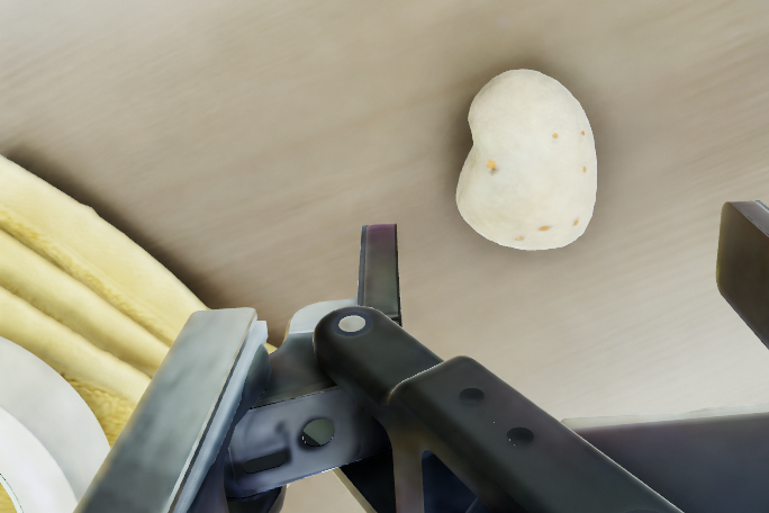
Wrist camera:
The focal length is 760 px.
TCP correction for point (748, 350): 91 mm to the right, then 81 mm down.
gripper advance needed to reach the beige potato: 41 mm.
hand move to point (467, 24): 12 mm to the left, then 36 mm up, then 75 mm forward.
point (591, 3) left-right offset from the jaws: 25 mm to the right.
